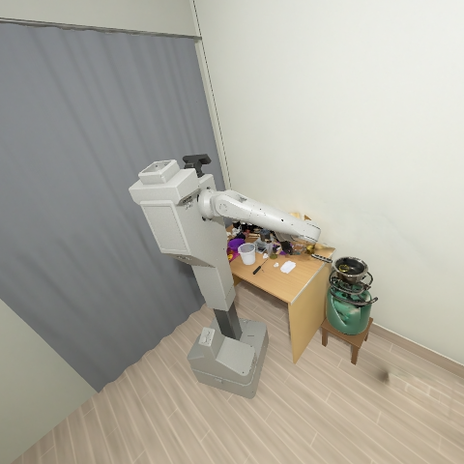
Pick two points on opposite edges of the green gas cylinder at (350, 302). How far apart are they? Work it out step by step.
Physical span ~ 38.4 cm
Endpoints: (349, 335), (352, 283)
Span in the image = sqrt((352 - 349)**2 + (335 - 283)**2) = 52 px
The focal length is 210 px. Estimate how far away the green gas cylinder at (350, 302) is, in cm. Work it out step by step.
Distance from the camera = focal length * physical span / span in the image = 210 * 38.4 / 52 = 155.1 cm
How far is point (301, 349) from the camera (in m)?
1.73
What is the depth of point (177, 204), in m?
0.90
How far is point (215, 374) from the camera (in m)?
1.49
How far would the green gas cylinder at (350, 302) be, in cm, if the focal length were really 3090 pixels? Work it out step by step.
Distance from the camera = focal length * physical span / span in the image = 3090 * 38.4 / 52 = 2281.8 cm
